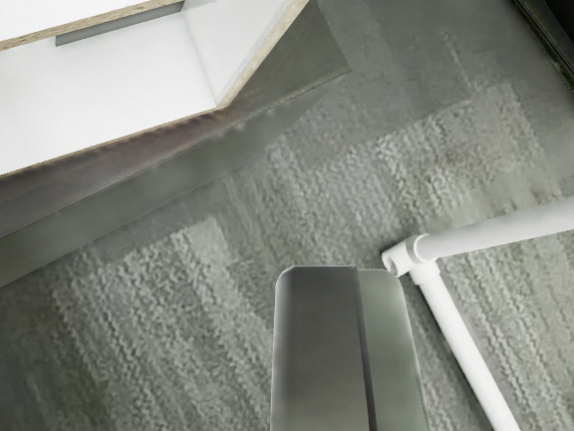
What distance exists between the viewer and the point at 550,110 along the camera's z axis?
4.400 ft

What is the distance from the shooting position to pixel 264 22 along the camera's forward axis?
0.514 metres

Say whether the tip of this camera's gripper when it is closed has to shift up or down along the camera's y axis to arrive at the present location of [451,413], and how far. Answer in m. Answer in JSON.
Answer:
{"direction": "down", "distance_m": 0.271}

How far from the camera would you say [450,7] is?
131.7cm

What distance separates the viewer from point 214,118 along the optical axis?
69.9cm

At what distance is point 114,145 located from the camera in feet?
2.217

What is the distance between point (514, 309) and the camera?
4.217ft

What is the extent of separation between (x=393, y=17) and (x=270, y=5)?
831 millimetres

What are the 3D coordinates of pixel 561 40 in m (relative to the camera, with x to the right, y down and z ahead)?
(0.425, -0.271, 1.335)

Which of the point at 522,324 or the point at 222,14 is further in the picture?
the point at 522,324

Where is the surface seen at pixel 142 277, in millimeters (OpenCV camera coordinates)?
(-193, 83, 1149)

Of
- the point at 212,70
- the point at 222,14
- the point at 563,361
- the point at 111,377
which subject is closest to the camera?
the point at 222,14

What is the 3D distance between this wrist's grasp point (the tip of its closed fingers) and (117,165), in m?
0.610

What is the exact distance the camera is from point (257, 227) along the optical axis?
1198 mm

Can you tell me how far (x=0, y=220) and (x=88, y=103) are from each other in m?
0.111

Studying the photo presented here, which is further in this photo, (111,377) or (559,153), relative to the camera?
(559,153)

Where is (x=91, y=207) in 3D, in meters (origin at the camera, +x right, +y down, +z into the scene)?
(-0.171, -0.007, 0.751)

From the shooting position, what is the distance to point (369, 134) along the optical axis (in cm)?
125.8

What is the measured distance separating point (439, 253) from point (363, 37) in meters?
0.351

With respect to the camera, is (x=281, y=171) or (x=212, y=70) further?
(x=281, y=171)

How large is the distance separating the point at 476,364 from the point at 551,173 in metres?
0.327

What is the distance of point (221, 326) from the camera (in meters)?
1.169

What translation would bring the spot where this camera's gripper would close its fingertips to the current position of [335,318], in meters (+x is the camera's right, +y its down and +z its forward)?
(-0.001, -0.005, -0.015)

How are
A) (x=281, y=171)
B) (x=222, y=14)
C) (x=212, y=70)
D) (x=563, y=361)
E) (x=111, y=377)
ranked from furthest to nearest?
1. (x=563, y=361)
2. (x=281, y=171)
3. (x=111, y=377)
4. (x=212, y=70)
5. (x=222, y=14)

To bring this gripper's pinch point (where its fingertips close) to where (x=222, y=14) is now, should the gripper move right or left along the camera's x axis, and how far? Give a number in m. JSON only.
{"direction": "left", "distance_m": 0.049}

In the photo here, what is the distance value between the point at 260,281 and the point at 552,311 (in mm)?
454

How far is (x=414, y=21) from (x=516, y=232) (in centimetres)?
45.3
